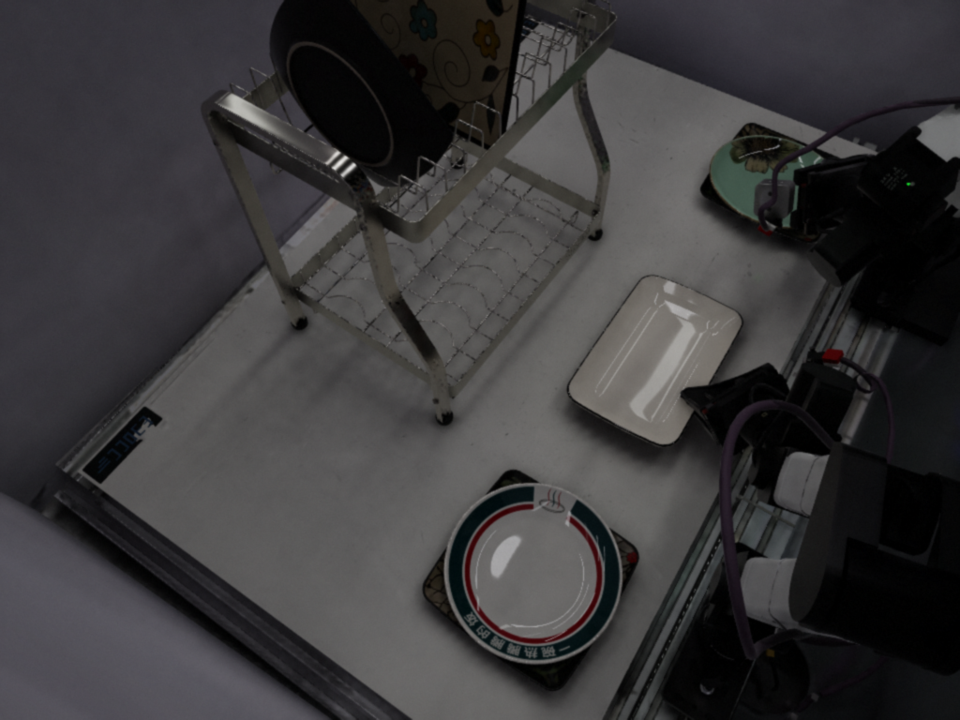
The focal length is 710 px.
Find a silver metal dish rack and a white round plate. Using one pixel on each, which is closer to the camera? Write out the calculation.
Silver metal dish rack: pixel (227, 122), depth ≈ 70.6 cm
White round plate: pixel (505, 571), depth ≈ 83.8 cm
Compare the depths: 70.6 < 83.8
Answer: silver metal dish rack
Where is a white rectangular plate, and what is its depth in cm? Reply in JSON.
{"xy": [617, 389], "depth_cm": 94.6}
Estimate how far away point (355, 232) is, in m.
1.05
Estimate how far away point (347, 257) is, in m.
1.09
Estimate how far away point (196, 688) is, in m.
0.46
